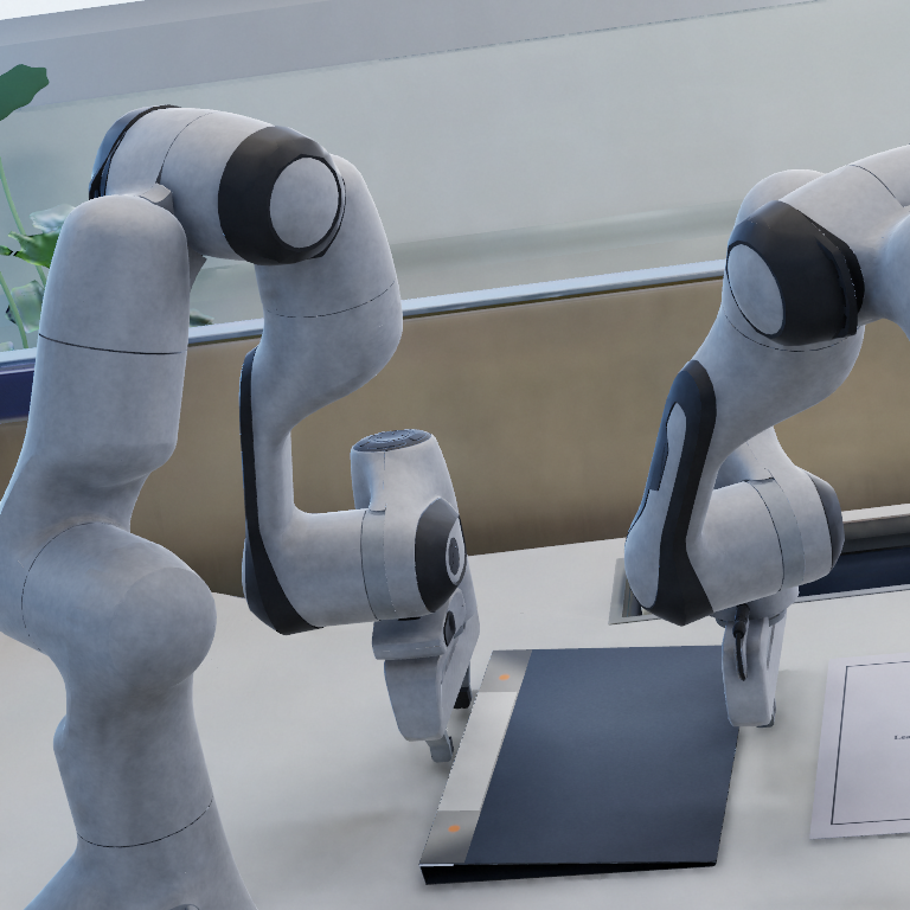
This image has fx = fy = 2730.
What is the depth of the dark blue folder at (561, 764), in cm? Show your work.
Real size ≈ 24.8 cm
Opposite edges: (451, 767), (733, 761)
Size in the image = √((733 - 451)² + (767 - 761)²) = 282 px
Depth = focal length × real size / size in the image = 2730 × 24.8 / 282 = 240.1 cm
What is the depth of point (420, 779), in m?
2.424
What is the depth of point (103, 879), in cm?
211.2
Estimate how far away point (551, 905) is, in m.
2.206
